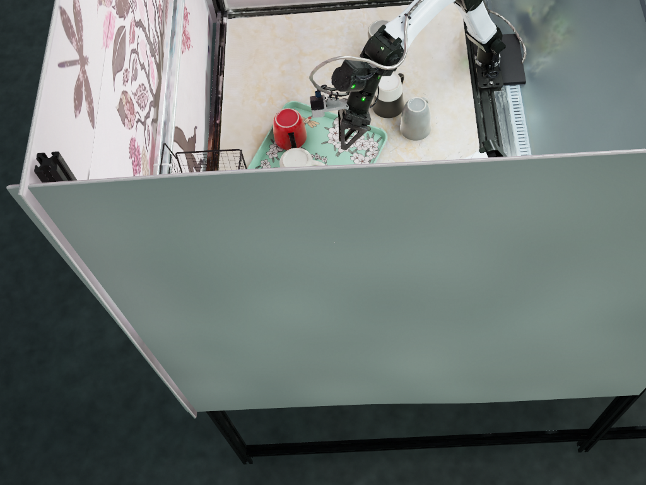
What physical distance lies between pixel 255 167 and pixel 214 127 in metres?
0.204

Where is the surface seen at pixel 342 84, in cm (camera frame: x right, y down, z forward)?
(4.4, -36.1, 182.5)

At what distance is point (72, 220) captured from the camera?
3.620 feet

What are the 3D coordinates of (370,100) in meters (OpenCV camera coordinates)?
(0.114, -0.339, 1.904)

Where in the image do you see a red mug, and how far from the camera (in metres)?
[287, 128], 2.085 metres

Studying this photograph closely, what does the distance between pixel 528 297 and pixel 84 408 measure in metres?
1.783

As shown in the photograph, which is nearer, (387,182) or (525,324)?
(387,182)

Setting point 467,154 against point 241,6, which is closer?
point 467,154

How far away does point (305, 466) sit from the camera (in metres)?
2.513

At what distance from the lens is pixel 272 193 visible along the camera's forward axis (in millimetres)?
1061

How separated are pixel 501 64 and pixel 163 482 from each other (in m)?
1.636

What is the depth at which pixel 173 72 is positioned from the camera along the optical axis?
5.785 feet

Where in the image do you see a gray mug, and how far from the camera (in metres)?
(416, 121), 2.076 metres

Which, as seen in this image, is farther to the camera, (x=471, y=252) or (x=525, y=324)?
(x=525, y=324)

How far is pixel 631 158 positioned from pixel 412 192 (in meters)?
0.278

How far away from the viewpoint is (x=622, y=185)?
1.057 meters

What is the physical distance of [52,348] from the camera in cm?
276.6

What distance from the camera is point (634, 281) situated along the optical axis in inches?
52.20

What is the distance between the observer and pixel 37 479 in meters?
2.558
